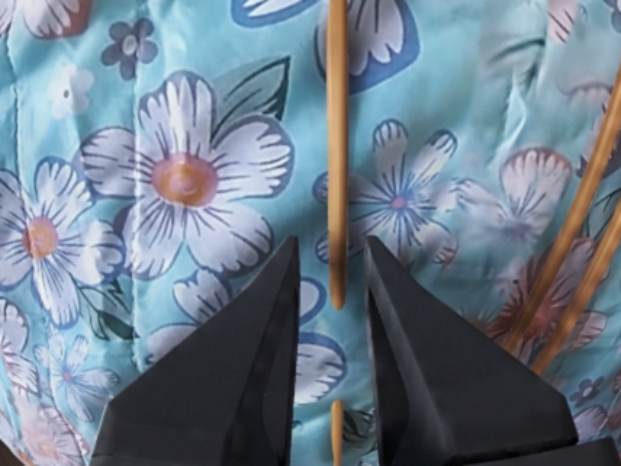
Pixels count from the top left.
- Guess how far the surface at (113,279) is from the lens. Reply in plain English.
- Maybe 5.2 in.
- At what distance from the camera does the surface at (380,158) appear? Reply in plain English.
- About 4.6 in from the camera.
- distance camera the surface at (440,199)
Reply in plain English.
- Approximately 4.9 in.
